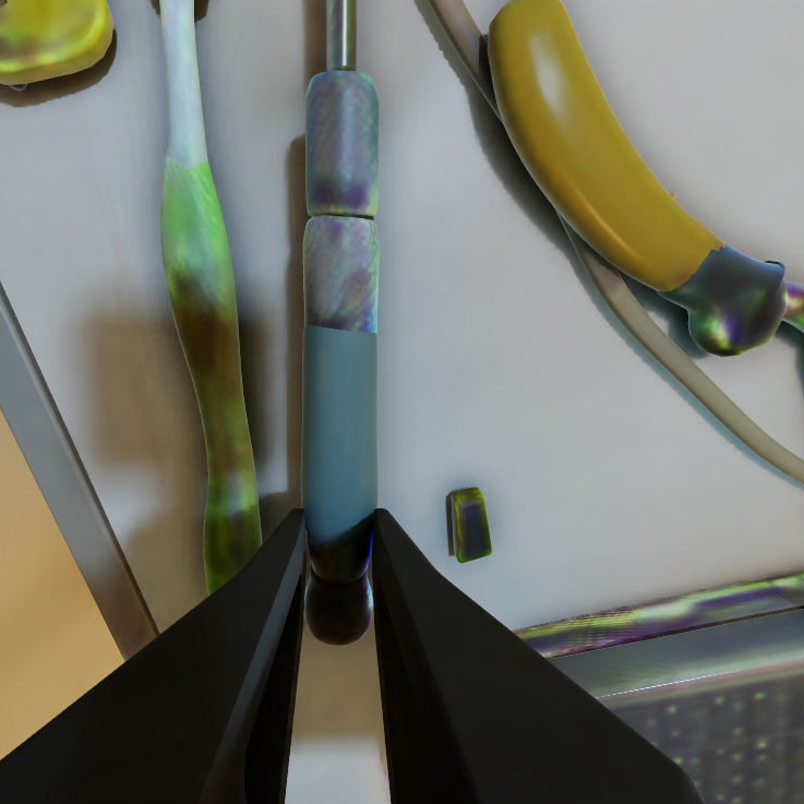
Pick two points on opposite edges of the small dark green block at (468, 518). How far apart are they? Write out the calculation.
Physical span ≈ 2.0 cm
Edge pixels: (464, 488), (474, 559)
Span in the image = sqrt((474 - 464)^2 + (559 - 488)^2) = 72 px
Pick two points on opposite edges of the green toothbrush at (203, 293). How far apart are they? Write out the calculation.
Physical span ≈ 1.4 cm
Edge pixels: (169, 298), (234, 289)
Span in the image = sqrt((234 - 169)^2 + (298 - 289)^2) = 66 px
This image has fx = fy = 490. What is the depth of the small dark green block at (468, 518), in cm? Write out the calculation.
Depth = focal length * physical span / span in the image = 490 * 2.0 / 72 = 13.6 cm
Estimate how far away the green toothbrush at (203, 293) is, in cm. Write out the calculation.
Depth = focal length * physical span / span in the image = 490 * 1.4 / 66 = 10.4 cm
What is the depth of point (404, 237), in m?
0.113
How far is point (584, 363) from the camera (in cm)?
12.4
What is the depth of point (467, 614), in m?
0.065
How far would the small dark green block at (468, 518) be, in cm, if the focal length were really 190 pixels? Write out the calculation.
Depth = focal length * physical span / span in the image = 190 * 2.0 / 72 = 5.3 cm
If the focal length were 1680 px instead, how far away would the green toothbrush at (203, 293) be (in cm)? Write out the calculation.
Depth = focal length * physical span / span in the image = 1680 * 1.4 / 66 = 35.6 cm
